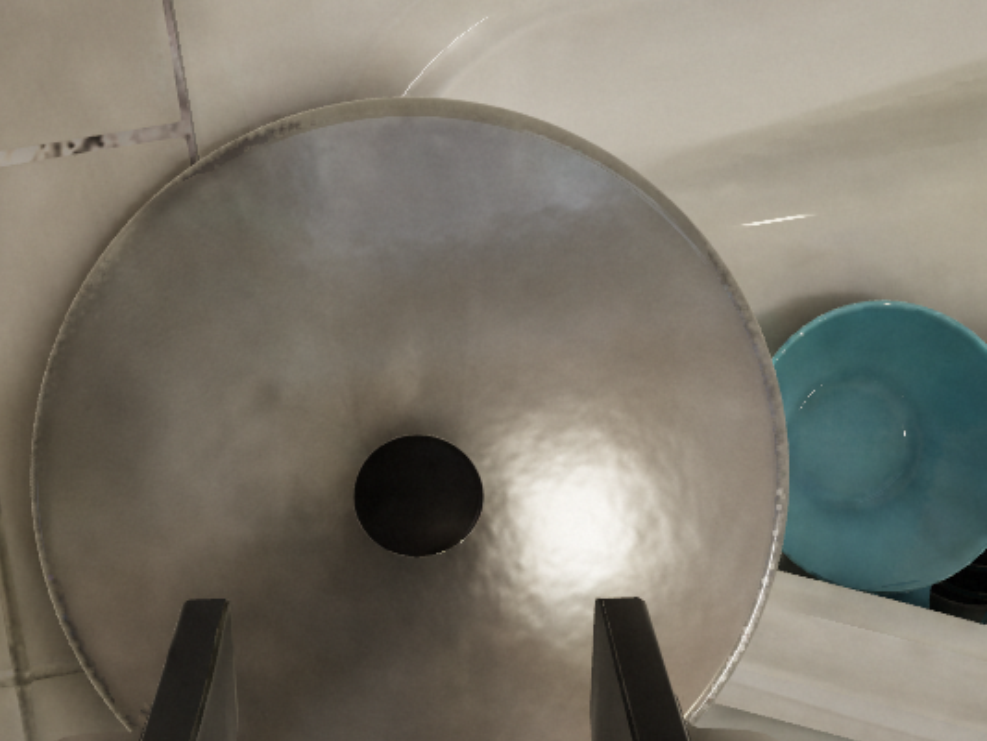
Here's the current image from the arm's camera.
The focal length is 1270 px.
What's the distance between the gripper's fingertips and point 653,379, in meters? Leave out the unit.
0.098
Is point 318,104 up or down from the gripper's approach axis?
up
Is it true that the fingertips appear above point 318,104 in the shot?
no
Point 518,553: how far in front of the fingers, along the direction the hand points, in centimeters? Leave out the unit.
7.1
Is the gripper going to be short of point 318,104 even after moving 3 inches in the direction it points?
yes
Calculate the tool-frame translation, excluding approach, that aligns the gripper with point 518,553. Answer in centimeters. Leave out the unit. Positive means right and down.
(+2.2, +2.3)
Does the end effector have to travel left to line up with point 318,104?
yes
